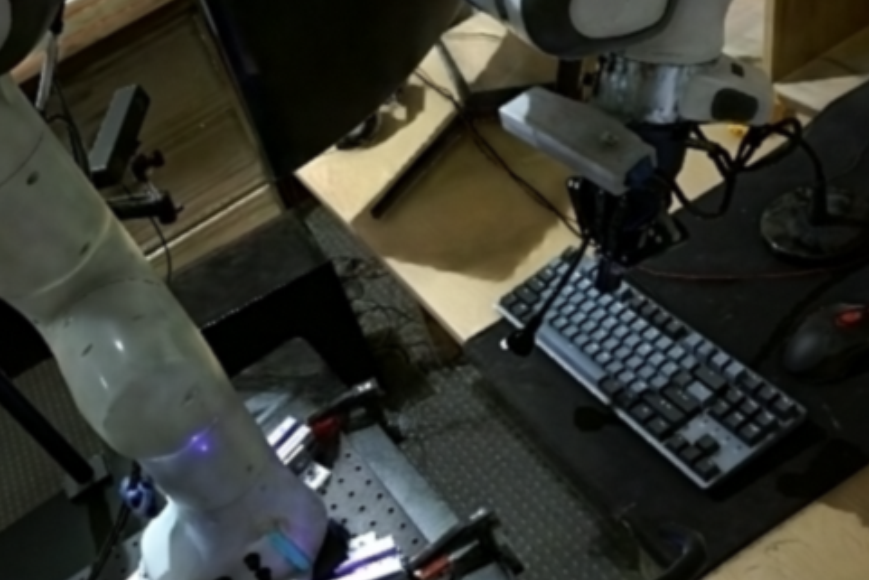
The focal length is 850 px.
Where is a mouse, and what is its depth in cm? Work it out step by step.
Location: (837, 342)
Edge pixels: (814, 312), (852, 362)
Size in pixels = √((852 - 814)² + (362 - 312)²) = 63 px
True size ≈ 6.3 cm
Depth = focal length × true size / size in pixels = 850 × 6.3 / 63 = 85.0 cm
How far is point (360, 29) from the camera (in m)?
1.18
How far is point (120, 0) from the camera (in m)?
2.02
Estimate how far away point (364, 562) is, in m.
0.90
